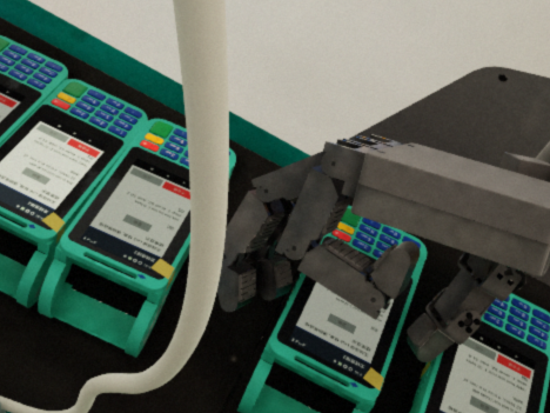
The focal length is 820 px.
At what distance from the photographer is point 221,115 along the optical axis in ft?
0.36

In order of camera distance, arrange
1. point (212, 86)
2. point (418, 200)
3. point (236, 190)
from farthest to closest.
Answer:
point (236, 190)
point (418, 200)
point (212, 86)

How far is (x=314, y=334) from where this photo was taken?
0.53 m

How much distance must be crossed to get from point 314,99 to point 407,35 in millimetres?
263

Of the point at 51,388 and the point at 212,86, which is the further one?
the point at 51,388

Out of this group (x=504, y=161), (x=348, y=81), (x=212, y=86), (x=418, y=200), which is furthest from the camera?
(x=348, y=81)

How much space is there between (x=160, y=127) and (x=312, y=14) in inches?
43.57

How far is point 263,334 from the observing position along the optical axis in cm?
57.9

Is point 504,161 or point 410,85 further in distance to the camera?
point 410,85

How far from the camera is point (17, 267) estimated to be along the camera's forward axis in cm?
56.8

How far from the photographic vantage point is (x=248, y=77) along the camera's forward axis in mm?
1564

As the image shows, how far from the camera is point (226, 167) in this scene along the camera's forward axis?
0.399ft

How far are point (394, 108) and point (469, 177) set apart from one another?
3.835ft

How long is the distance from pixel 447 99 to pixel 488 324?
570mm

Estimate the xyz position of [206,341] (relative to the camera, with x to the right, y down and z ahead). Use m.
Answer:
(-0.047, 0.093, 0.568)

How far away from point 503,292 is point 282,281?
13.8 cm

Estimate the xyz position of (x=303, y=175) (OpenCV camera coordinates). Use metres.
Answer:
(0.017, -0.018, 0.487)

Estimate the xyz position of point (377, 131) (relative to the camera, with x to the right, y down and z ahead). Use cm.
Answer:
(13.1, -9.6, 105.5)

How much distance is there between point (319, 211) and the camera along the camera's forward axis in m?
0.45

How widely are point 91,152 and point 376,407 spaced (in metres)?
0.27

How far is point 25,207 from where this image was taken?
532mm

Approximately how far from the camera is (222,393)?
1.818 feet

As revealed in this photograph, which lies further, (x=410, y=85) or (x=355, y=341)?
(x=410, y=85)
